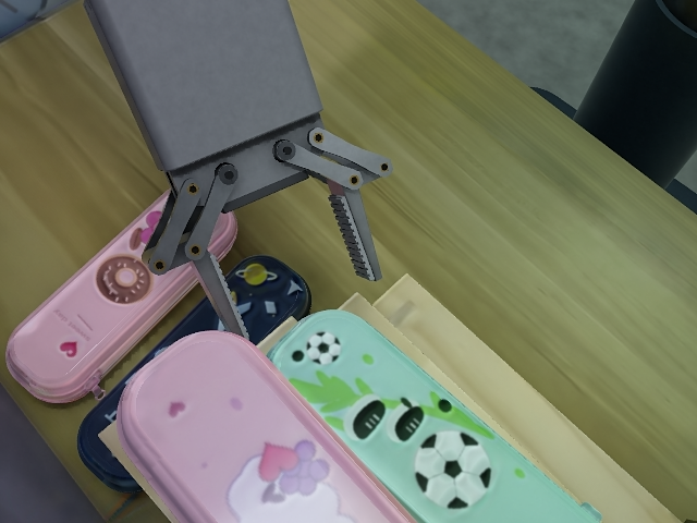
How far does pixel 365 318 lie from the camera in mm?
538

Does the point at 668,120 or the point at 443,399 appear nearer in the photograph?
the point at 443,399

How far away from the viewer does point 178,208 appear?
398 millimetres

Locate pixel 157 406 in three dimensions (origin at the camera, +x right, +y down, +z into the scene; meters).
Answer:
(-0.084, 0.064, 0.336)

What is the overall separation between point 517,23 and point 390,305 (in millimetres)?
1426

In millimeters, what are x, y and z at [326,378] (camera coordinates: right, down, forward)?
(-12, 63, 409)

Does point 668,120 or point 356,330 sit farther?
point 668,120

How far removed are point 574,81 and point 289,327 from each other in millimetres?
1493

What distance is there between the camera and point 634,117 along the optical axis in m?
0.874

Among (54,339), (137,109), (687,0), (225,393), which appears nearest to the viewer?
(225,393)

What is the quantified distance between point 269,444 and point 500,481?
0.131m

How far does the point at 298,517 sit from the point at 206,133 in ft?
0.645

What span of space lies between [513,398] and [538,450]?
0.042 m

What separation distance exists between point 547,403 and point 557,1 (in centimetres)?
154.7

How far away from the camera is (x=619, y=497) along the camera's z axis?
1.812 ft

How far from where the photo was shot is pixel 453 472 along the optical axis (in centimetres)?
39.0

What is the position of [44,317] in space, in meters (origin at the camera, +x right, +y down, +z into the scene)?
(-0.239, 0.044, 0.596)

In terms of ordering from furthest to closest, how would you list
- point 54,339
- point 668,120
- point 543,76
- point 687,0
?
point 543,76, point 668,120, point 687,0, point 54,339

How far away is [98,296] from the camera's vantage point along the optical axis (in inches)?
23.89

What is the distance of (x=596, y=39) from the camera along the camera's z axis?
1833mm

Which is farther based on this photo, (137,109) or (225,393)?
(137,109)

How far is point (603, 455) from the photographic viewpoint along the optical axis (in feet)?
1.855

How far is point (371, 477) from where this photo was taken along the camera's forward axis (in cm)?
34.3
